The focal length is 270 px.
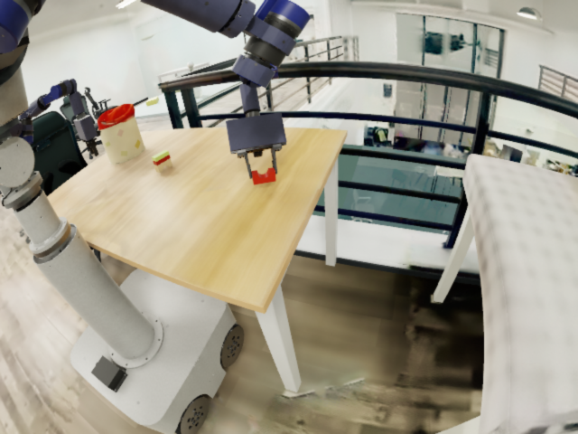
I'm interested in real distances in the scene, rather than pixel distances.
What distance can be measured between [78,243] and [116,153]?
62.4cm

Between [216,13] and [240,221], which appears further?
[240,221]

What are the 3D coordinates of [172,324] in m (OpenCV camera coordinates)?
(-0.433, 0.396, 0.892)

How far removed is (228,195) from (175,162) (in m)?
0.382

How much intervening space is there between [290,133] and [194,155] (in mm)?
384

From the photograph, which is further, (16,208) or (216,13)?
(16,208)

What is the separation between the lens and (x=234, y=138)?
669mm

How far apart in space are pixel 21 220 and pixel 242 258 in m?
0.553

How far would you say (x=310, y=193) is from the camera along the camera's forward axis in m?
0.691

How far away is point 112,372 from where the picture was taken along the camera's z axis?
68.7cm

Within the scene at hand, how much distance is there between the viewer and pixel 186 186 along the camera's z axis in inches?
31.28

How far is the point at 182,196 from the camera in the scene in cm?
75.0

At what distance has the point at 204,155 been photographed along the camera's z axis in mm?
972

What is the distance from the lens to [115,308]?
2.184 feet

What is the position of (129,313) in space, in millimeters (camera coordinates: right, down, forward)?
(-507, 306, 728)

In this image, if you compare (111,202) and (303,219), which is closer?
(303,219)

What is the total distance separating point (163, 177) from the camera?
0.869m
